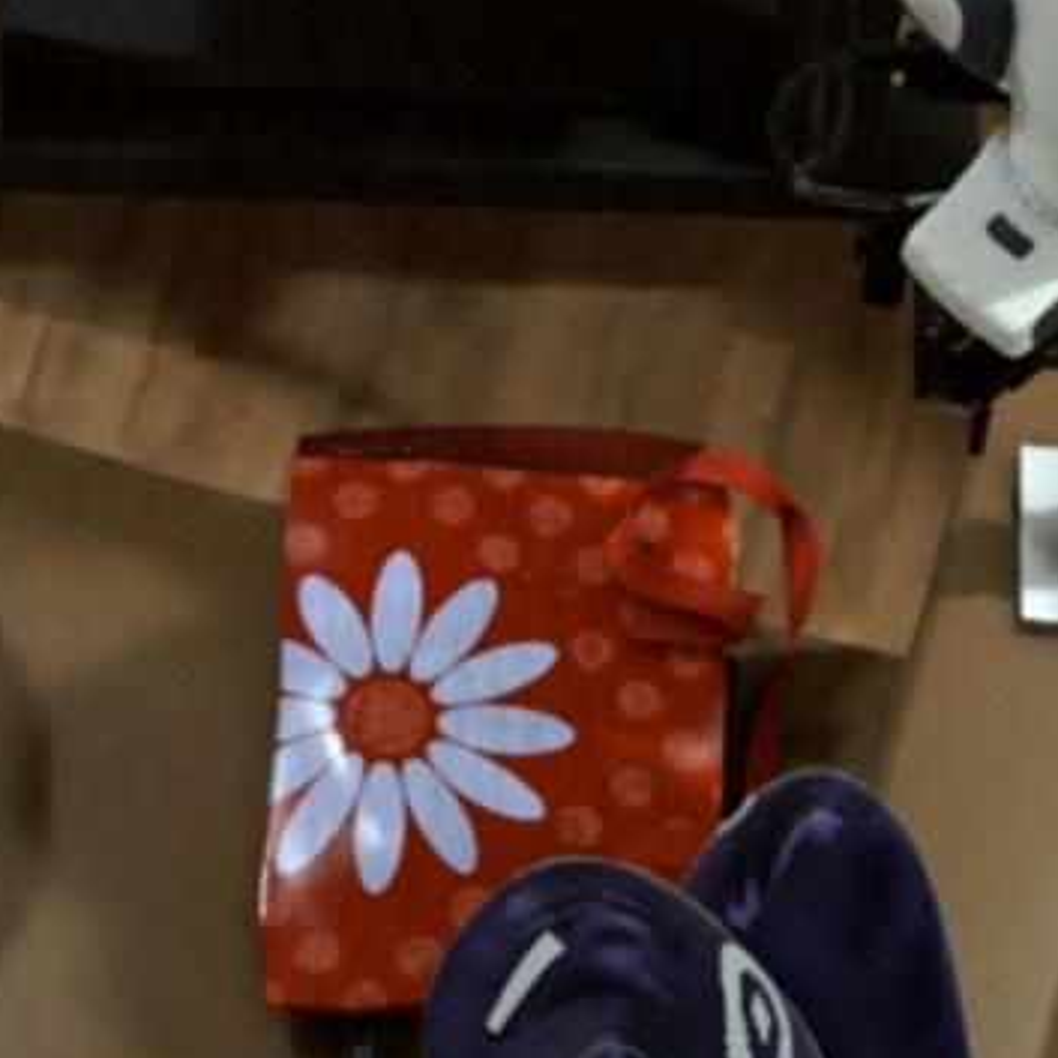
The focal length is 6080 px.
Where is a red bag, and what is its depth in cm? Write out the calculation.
Position in the image: (585, 666)
Endpoints: (279, 707), (779, 743)
Size in pixels = √((779 - 279)² + (743 - 707)²) = 501 px
Real size ≈ 22.7 cm
Distance from the camera = focal length × real size / size in pixels = 6080 × 22.7 / 501 = 275.5 cm
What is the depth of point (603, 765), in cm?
272.5
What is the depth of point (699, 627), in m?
2.761
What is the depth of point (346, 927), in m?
2.672
